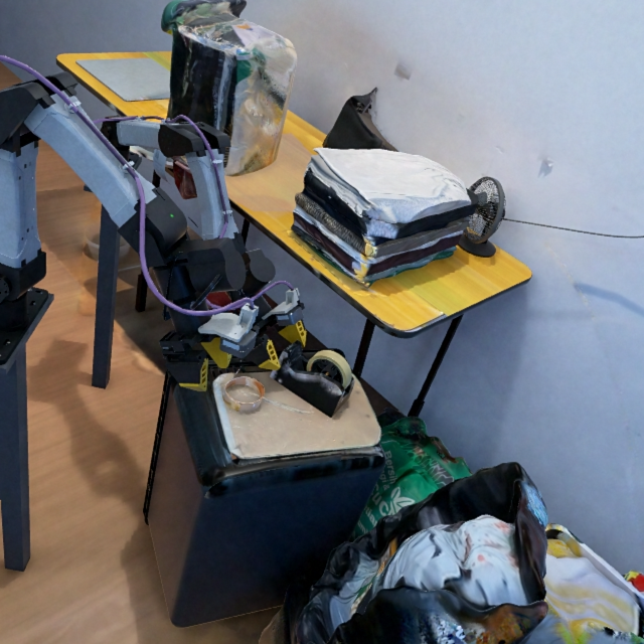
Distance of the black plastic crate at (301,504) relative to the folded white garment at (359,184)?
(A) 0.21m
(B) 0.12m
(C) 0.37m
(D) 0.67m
(D) 0.67m
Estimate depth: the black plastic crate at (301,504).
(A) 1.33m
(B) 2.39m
(A) 1.33m
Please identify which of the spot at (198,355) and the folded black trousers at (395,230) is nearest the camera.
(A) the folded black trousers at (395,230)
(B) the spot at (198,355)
(B) the spot at (198,355)
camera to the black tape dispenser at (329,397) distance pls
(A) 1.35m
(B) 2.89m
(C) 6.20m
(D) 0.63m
(A) 1.35m
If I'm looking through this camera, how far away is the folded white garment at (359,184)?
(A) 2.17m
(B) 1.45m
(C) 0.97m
(B) 1.45m
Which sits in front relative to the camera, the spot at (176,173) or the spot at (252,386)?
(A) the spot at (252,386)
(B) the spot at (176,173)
(A) the spot at (252,386)
